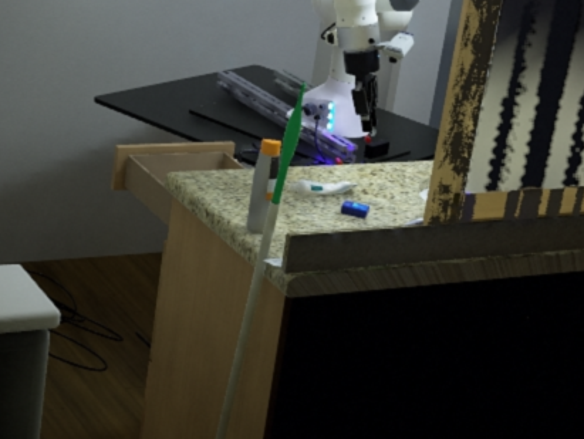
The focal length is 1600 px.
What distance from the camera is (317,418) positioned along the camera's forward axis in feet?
10.646

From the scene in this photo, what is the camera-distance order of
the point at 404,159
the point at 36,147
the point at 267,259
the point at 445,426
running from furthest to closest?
the point at 36,147, the point at 404,159, the point at 445,426, the point at 267,259

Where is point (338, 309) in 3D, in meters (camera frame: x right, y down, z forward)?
(0.093, 0.177, 3.161)

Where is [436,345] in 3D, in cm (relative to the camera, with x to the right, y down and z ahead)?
(30.2, 26.4, 332.7)

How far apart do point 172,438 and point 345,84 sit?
1.057m

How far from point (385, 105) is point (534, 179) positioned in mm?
1658

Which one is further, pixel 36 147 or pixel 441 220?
pixel 36 147

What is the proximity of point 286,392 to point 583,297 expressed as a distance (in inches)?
29.03

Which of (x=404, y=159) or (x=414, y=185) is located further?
(x=404, y=159)

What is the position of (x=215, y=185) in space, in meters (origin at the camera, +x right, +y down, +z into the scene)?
(-0.166, -0.074, 3.458)

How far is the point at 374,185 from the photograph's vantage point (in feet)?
11.836

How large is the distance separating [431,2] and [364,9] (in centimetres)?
155.1

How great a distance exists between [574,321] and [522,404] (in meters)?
0.216

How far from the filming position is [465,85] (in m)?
3.090

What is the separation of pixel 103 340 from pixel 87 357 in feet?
0.405

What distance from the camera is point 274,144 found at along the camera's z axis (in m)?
3.164

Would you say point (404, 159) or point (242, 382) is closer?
point (242, 382)

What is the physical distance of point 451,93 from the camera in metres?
3.082

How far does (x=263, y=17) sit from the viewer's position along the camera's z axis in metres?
5.106

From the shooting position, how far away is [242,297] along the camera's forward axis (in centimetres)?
323.3

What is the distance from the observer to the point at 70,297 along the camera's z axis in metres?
4.834

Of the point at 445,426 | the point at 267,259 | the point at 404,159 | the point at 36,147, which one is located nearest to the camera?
the point at 267,259

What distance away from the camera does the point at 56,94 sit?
4.861 meters
